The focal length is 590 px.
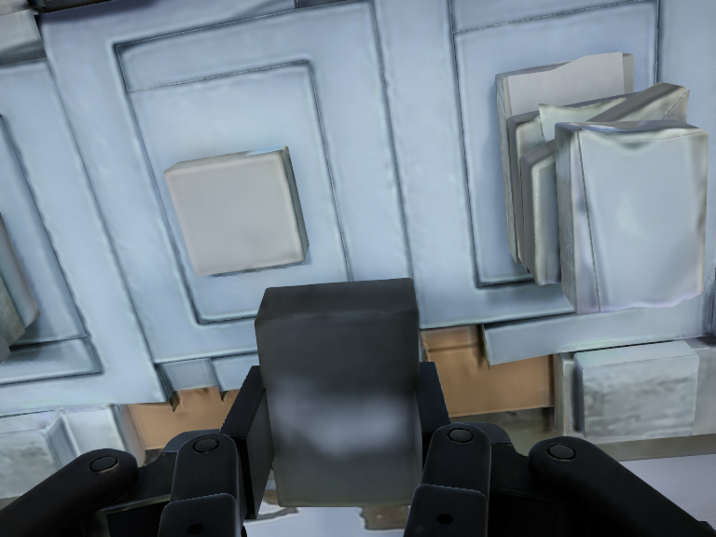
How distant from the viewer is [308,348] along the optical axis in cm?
14.2

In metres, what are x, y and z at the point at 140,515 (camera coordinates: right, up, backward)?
(-0.041, -0.047, -0.111)

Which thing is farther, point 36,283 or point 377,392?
point 36,283

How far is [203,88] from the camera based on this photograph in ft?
0.827

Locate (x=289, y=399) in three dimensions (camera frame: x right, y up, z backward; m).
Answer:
(-0.017, -0.033, -0.148)

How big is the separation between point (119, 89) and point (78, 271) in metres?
0.094

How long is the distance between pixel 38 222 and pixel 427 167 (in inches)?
7.33

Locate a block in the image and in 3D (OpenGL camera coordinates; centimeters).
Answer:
(321, 360), at (-0.9, -2.2, -14.3)

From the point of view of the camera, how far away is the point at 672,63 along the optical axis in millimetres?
239

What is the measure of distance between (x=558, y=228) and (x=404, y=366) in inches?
3.71

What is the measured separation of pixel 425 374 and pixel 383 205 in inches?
5.13

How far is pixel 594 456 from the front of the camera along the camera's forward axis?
10.8 centimetres

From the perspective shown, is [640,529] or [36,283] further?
[36,283]

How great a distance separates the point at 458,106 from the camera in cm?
25.0

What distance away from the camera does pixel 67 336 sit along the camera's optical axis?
304mm

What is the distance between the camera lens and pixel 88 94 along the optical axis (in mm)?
256

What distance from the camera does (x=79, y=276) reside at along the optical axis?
290 millimetres

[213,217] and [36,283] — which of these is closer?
[213,217]
